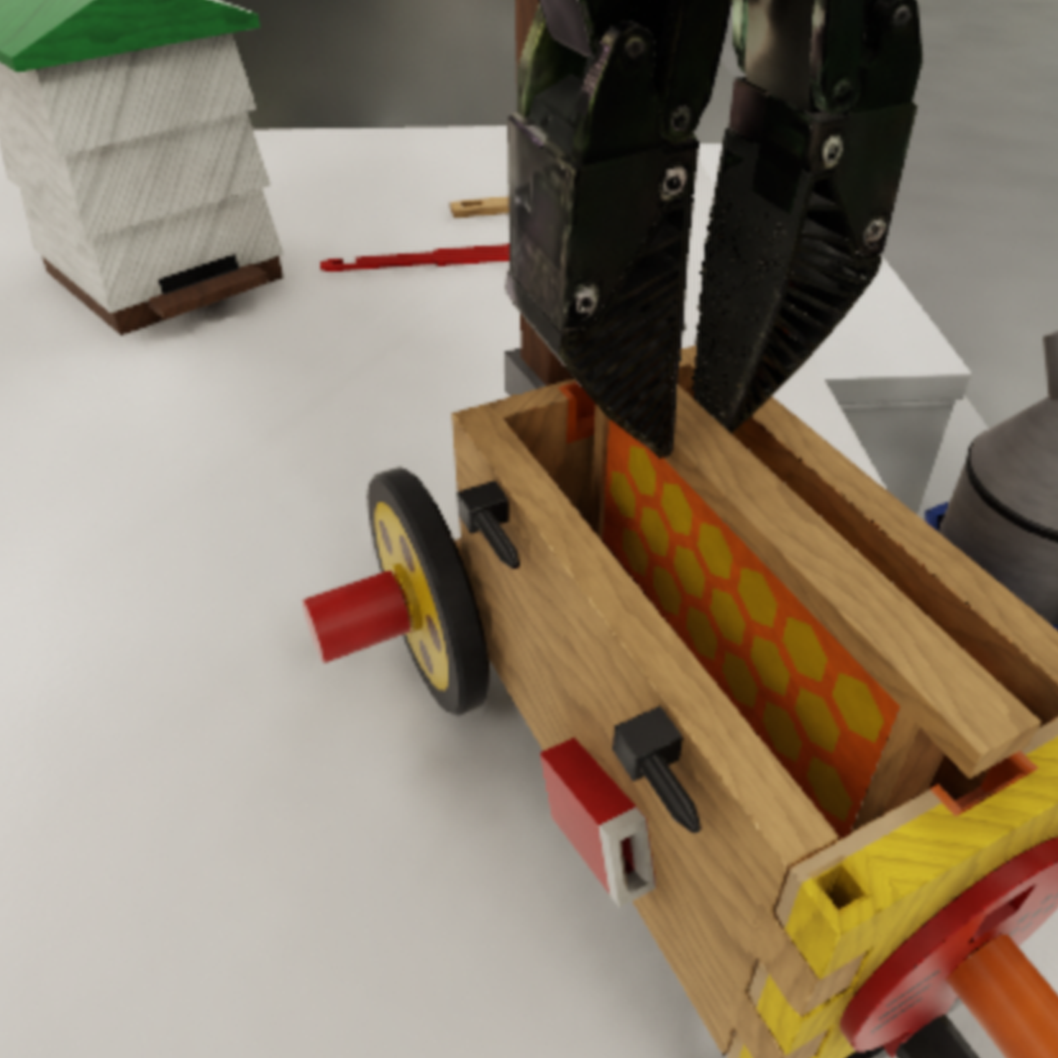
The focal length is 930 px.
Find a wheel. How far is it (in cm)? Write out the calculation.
Pixel: (429, 641)
Edges: (388, 469), (471, 709)
Span in pixels = √((471 − 388)² + (709 − 469)²) = 254 px
Real span ≈ 7.6 cm
Distance = focal length × real span ÷ span in pixels = 930 × 7.6 ÷ 254 = 27.8 cm
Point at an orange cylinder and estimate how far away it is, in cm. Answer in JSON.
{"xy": [1041, 1038], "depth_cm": 16.1}
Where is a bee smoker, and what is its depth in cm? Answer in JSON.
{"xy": [1049, 511], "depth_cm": 20.2}
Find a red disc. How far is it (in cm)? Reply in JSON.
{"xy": [1013, 903], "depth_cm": 17.2}
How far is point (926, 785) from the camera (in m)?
0.180
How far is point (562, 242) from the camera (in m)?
0.158
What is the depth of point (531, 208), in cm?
16.7
